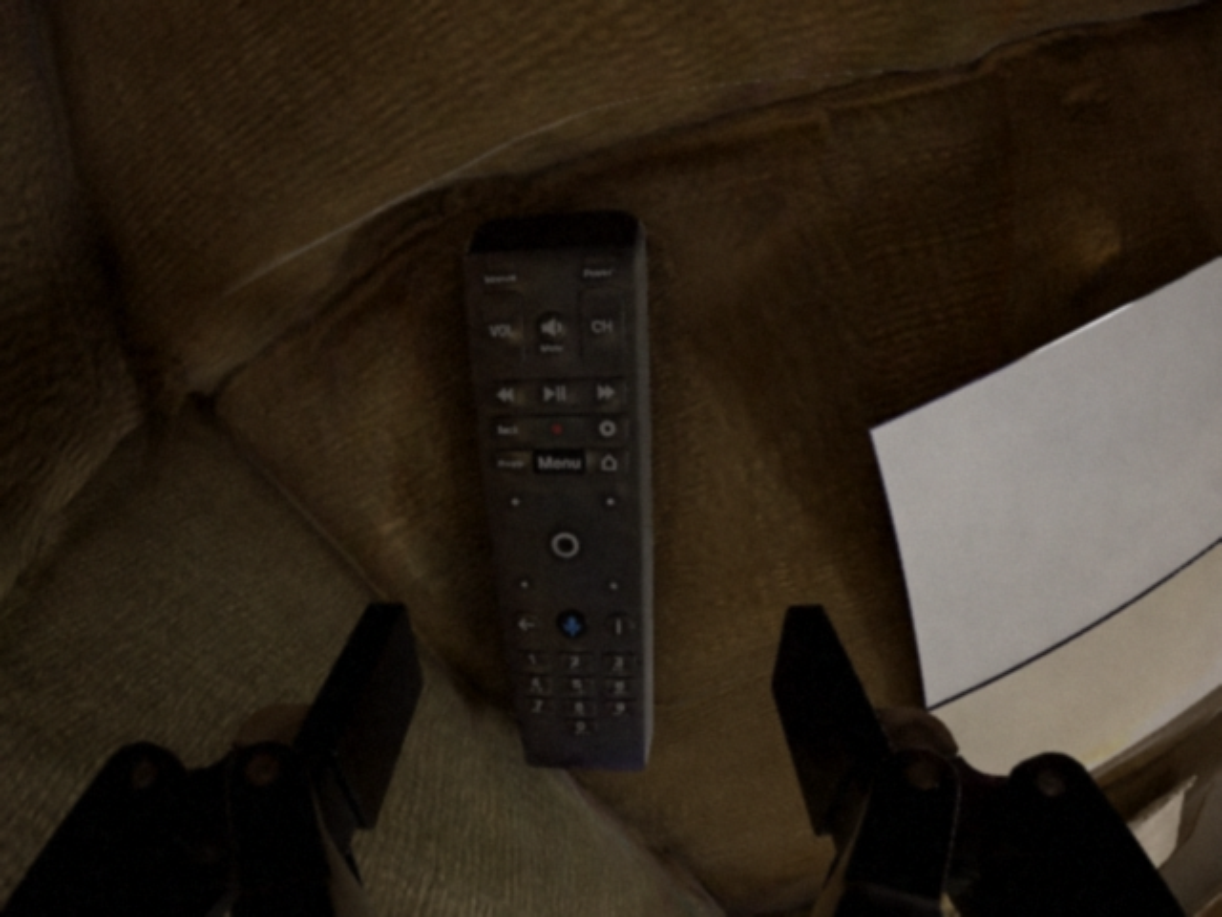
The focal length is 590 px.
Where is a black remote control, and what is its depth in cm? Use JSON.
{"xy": [573, 673], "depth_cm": 17.7}
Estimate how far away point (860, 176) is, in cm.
14.7
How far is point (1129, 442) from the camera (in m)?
0.137
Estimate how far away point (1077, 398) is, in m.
0.128
